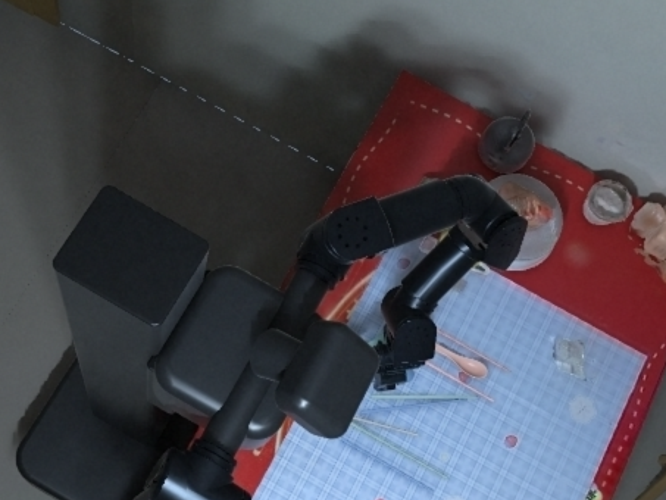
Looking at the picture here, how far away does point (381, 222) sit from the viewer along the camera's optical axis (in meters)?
1.689

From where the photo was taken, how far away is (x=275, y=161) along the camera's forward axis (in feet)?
10.481

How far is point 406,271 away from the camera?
236.3cm

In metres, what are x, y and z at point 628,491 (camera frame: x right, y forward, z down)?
(0.828, 3.063, 0.678)

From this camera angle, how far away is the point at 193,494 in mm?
1536

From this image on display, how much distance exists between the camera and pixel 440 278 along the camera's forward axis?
193.3 centimetres

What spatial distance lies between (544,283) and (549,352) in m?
0.156

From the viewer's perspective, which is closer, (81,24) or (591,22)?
(591,22)

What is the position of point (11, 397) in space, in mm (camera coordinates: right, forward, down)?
(-865, 2866, 397)

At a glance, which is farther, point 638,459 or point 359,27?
point 638,459

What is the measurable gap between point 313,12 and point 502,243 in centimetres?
91.3

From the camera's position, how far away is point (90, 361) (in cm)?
200.3

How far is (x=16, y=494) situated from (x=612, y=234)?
164.1 cm

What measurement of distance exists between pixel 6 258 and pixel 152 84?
2.220 feet

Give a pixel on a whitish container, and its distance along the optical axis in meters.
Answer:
(612, 194), 2.445 meters

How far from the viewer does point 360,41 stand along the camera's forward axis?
8.283 feet

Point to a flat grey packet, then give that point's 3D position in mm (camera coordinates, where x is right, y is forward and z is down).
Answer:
[563,349], at (500, 2362, 215)

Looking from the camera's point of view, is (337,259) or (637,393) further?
(637,393)

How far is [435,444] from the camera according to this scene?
225.6 cm
